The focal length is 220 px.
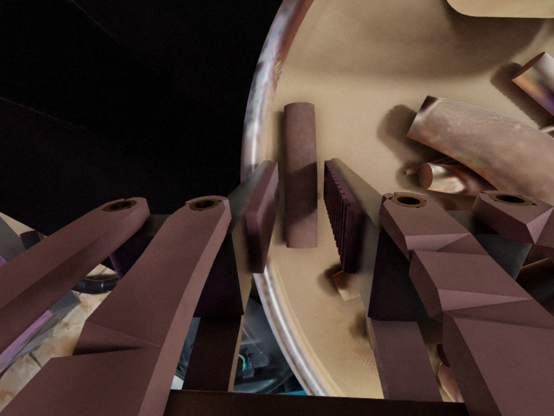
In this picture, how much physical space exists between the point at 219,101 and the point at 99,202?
0.283 metres

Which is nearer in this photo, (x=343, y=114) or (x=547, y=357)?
(x=547, y=357)

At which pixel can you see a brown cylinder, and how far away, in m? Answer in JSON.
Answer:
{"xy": [305, 207], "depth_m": 0.111}

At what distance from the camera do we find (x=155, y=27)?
0.403m

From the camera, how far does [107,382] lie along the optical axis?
0.017m

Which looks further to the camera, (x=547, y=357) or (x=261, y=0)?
(x=261, y=0)

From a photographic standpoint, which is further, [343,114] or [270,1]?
[270,1]

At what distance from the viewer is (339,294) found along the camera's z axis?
0.121 m

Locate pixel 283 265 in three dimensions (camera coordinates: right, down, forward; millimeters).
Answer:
(4, 32, 124)

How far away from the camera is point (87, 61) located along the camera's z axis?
0.297 metres

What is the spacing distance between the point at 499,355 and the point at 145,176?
46.9 cm

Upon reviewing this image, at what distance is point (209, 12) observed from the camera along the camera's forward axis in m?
0.393

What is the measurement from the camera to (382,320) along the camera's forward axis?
4.9cm

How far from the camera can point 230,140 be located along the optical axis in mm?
390

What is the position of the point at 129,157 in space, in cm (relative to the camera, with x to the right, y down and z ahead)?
(-26.6, -9.2, 40.9)

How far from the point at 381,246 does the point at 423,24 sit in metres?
0.144

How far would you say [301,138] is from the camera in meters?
0.111

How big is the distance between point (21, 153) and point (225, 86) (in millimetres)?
404
